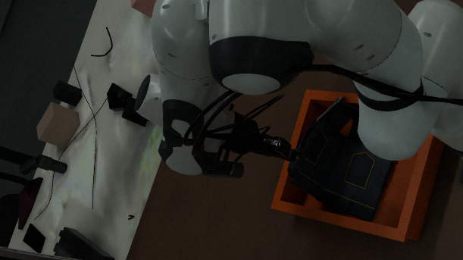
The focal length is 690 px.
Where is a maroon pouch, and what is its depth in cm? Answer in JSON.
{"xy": [26, 203], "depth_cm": 237.6}
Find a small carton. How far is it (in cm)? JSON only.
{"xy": [54, 131], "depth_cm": 228.7}
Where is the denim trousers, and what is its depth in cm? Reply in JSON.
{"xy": [345, 189], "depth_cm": 149.6}
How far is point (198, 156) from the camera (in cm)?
111.1
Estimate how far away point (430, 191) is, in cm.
137.3
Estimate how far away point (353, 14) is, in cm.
78.8
